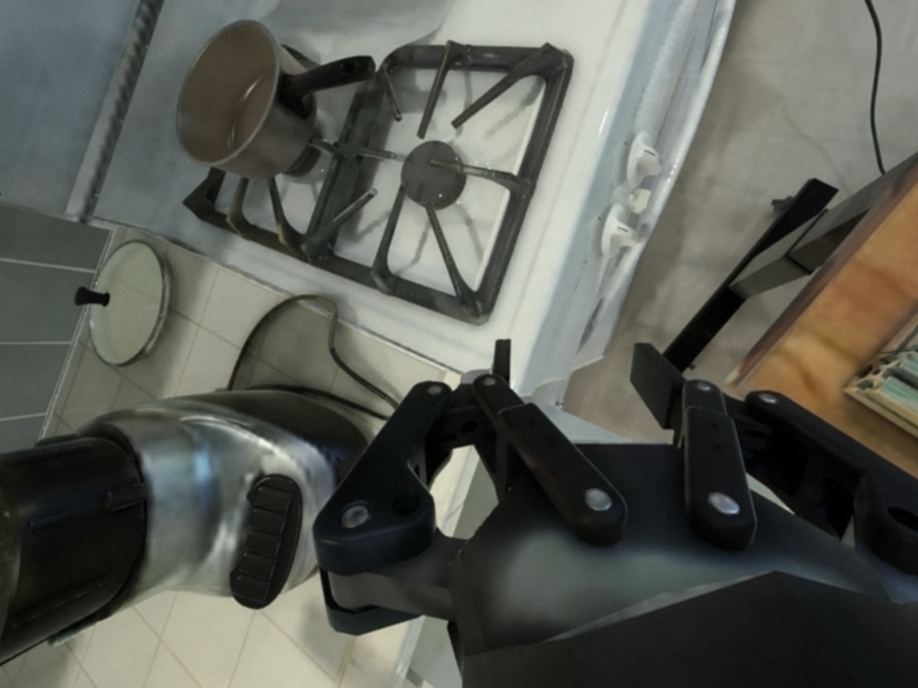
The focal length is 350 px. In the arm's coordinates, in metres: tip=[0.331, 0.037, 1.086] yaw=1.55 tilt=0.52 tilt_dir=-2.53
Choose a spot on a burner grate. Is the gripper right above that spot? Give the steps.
Burner grate: at (554, 71)
Going straight down, the gripper lands at: (613, 343)
Error right in the image: about -0.030 m
Error up in the image: about 0.246 m
Image right, in the arm's axes = (cos(yaw), sin(yaw)) = (cos(1.55), sin(1.55)) = (0.021, 1.000)
Image up, in the arm's axes = (-sin(yaw), cos(yaw)) = (-1.000, 0.021)
Move = error right * image right + error up * image up = -0.030 * (0.021, 1.000) + 0.246 * (-1.000, 0.021) = (-0.247, -0.025) m
New position = tip + move = (0.331, 0.037) + (-0.247, -0.025) = (0.084, 0.012) m
Length of the move = sqrt((-0.247)^2 + (-0.025)^2) = 0.248 m
Lined up (within 0.02 m)? 0.248 >= 0.02, so no
